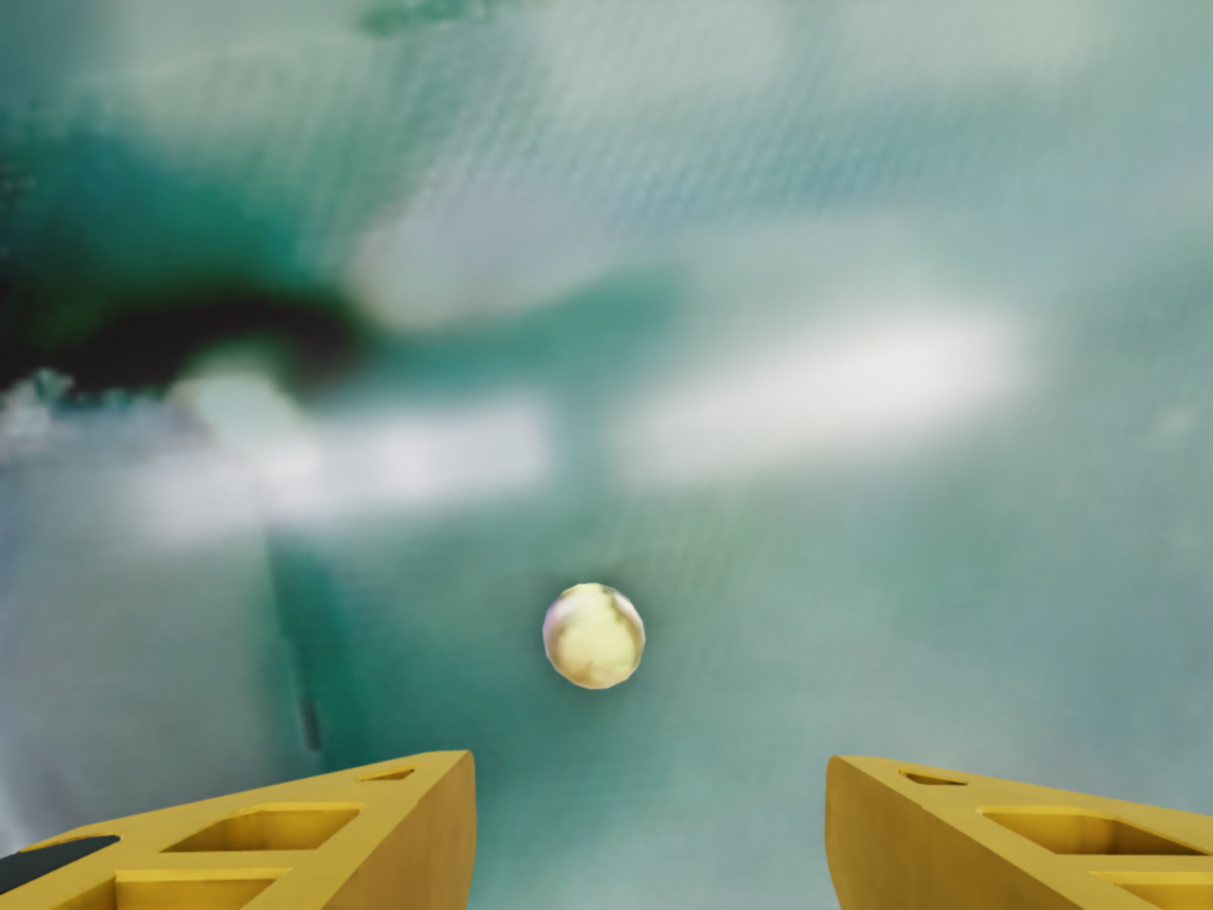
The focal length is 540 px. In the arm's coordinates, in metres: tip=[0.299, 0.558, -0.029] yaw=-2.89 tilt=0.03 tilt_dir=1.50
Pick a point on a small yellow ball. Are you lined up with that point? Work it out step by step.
Small yellow ball: pixel (606, 630)
Going straight down, the gripper lands at: (635, 666)
Offset right in the image ~ -0.005 m
Offset up in the image ~ 0.009 m
Image right, in the arm's axes = (cos(yaw), sin(yaw)) = (cos(-2.89), sin(-2.89)) = (-0.969, -0.249)
Image up, in the arm's axes = (-sin(yaw), cos(yaw)) = (0.249, -0.969)
Move = offset right * image right + offset up * image up = -0.005 * (-0.969, -0.249) + 0.009 * (0.249, -0.969) = (0.007, -0.007) m
Target = tip + move = (0.299, 0.558) + (0.007, -0.007) = (0.306, 0.551) m
Length of the move = sqrt(0.007**2 + (-0.007)**2) = 0.010 m
Lined up (within 0.02 m)? 0.010 < 0.02, so yes
